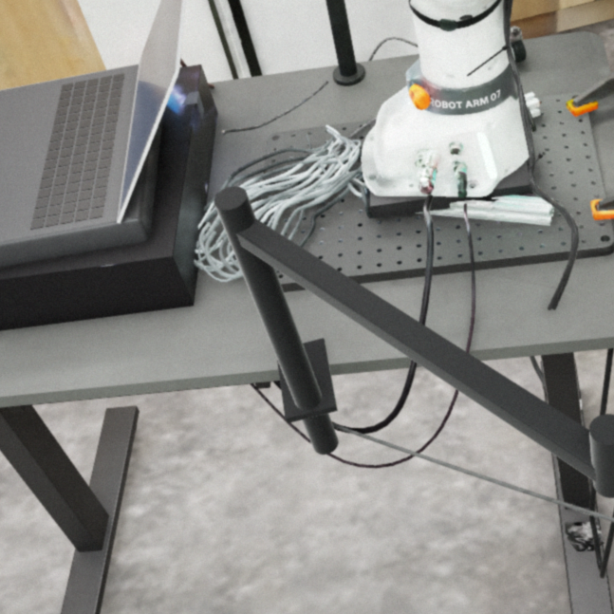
[request] In terms of depth, which comes first from the camera: the point at x=146, y=47 or the point at x=567, y=251? Answer in a sentence.
[reply] That's the point at x=567, y=251.
[request] depth of the laptop at x=96, y=195
No need to be exact. Tell me briefly.
[reply] Roughly 1.4 m from the viewpoint.
[request] How far is the laptop at x=96, y=195 away from the point at x=567, y=251? No need to be exact. Tell me briefly.
[reply] About 0.6 m apart.
[request] Estimate the camera's range to the black box at x=83, y=281. No need to be exact. Answer in a sentence.
[reply] I'd say 1.4 m.
[request] How far would I have to move to get from the point at x=106, y=424 to the black box at x=83, y=281 in a straight line? No need to be exact. Tell me briefly.
[reply] Best guess: 1.0 m.
[request] Depth of the point at x=247, y=432 from the viewer? No need to be exact. Tell me briefly.
[reply] 2.3 m from the camera.
[request] Looking at this photo, what's the depth of the point at x=276, y=528? No need to be exact. Tell me briefly.
[reply] 2.2 m or so.
[request] How far is the point at x=276, y=528 from the point at x=145, y=344? No need to be exact. Tell me briefly.
[reply] Around 0.9 m, point to point.
